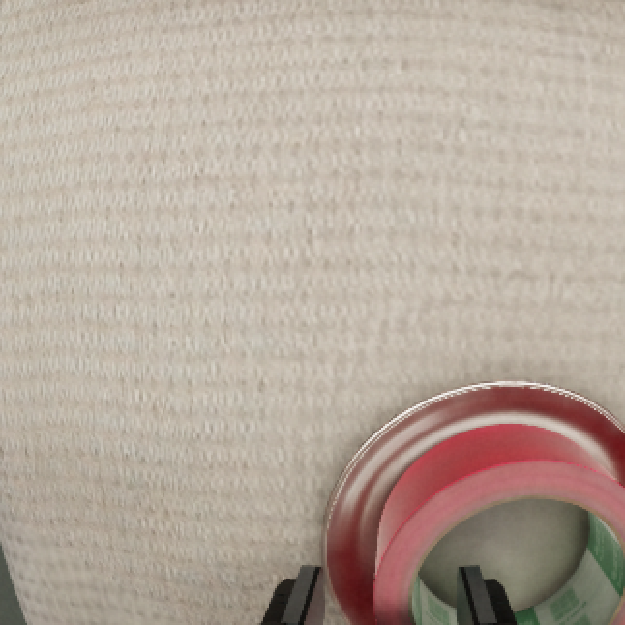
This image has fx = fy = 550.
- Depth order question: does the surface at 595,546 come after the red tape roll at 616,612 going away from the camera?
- Yes.
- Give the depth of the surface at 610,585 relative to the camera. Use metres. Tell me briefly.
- From where the picture was taken, the surface at 610,585 is about 0.164 m away.
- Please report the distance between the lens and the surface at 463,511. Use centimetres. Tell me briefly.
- The z-distance from the camera to the surface at 463,511 is 15.9 cm.
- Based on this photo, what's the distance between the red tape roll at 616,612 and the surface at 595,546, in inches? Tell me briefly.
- Between the red tape roll at 616,612 and the surface at 595,546, the distance is 1.4 in.
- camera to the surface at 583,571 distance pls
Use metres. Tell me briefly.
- The camera is separated from the surface at 583,571 by 0.190 m.
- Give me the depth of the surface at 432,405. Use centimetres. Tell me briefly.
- The estimated depth of the surface at 432,405 from the camera is 19.2 cm.
